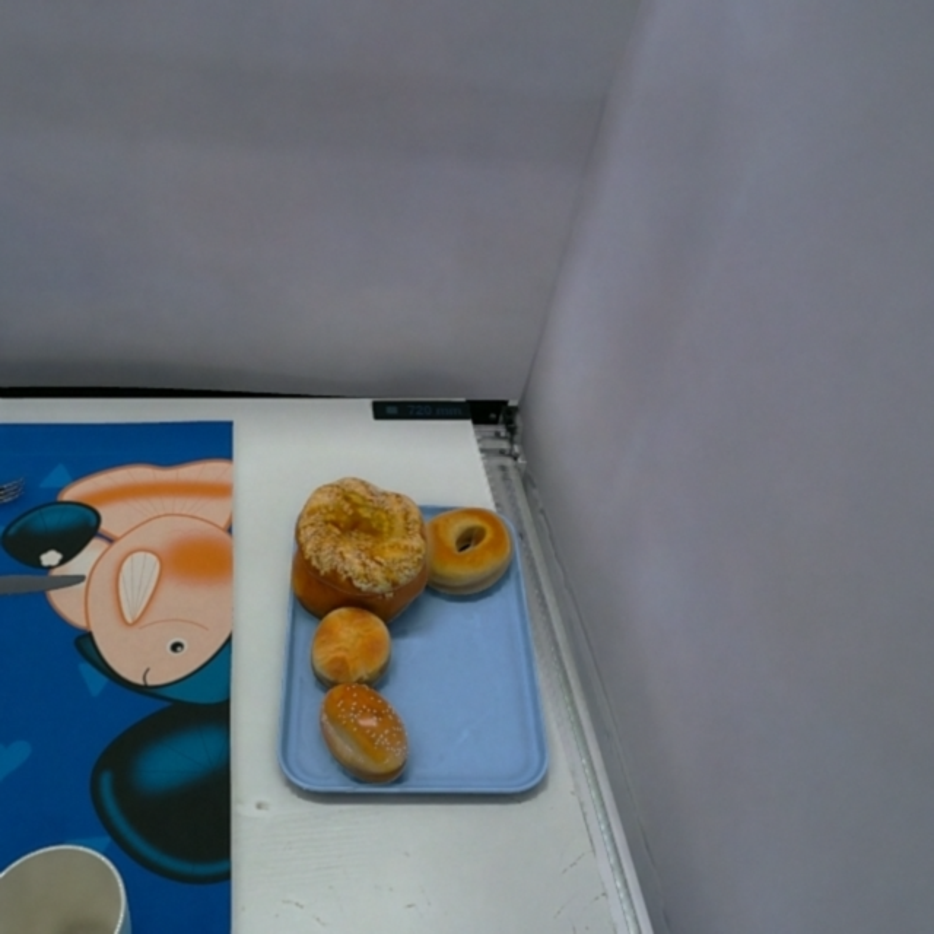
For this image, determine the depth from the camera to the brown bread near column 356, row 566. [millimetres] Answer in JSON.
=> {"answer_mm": 769}
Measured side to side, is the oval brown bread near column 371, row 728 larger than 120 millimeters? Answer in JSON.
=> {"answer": false}
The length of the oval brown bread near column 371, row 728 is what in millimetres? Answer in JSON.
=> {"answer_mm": 88}
